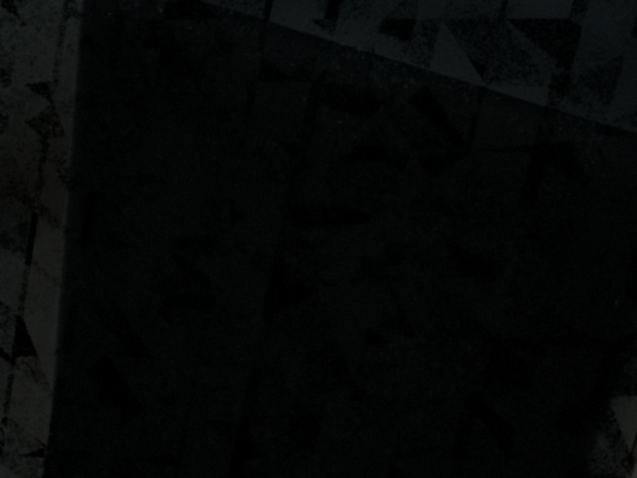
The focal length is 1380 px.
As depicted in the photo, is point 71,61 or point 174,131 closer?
point 174,131

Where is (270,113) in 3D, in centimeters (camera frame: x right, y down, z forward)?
(-2.2, -5.7, 62.9)

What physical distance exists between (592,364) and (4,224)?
17.58 inches

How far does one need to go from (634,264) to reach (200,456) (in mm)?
298

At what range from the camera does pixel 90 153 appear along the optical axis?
683 millimetres

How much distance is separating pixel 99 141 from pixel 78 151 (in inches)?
0.81

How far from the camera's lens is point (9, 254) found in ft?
3.041

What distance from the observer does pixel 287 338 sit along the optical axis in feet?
2.158

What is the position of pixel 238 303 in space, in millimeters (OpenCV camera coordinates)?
(-38, 31, 664)

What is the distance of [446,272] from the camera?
2.006 feet

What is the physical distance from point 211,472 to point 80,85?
20.4cm

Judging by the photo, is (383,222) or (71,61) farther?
(71,61)

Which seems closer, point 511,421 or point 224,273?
point 511,421

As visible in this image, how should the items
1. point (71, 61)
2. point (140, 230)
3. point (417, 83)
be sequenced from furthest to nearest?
point (71, 61), point (140, 230), point (417, 83)

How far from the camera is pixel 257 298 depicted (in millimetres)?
659

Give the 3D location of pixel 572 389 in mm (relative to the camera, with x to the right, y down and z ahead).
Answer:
(113, 67, 616)

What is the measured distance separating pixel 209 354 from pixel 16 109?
27.9cm

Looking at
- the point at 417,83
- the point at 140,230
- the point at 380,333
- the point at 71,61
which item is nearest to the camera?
the point at 417,83

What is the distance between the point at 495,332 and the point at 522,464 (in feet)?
0.217

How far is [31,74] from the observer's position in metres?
0.882

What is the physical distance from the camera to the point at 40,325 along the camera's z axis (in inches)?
39.13

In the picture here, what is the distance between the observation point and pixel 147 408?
0.707 meters

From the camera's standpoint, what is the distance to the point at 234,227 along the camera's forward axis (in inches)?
25.74
